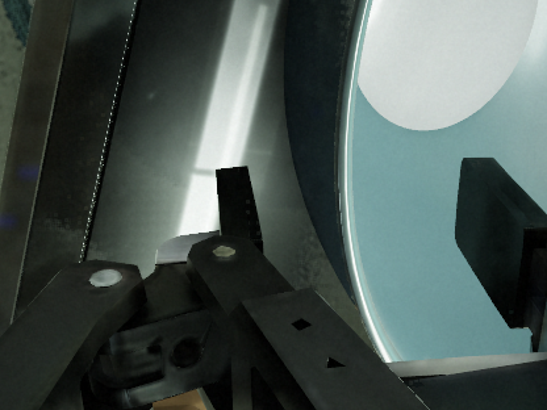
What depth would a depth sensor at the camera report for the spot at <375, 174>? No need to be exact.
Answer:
35 centimetres.
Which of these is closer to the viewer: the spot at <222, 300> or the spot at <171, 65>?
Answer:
The spot at <222, 300>.
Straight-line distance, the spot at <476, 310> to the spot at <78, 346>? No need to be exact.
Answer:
27 centimetres.
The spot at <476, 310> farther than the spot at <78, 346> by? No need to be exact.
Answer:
24 centimetres.
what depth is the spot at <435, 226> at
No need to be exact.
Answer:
36 centimetres.
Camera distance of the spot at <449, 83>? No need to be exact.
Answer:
37 centimetres.
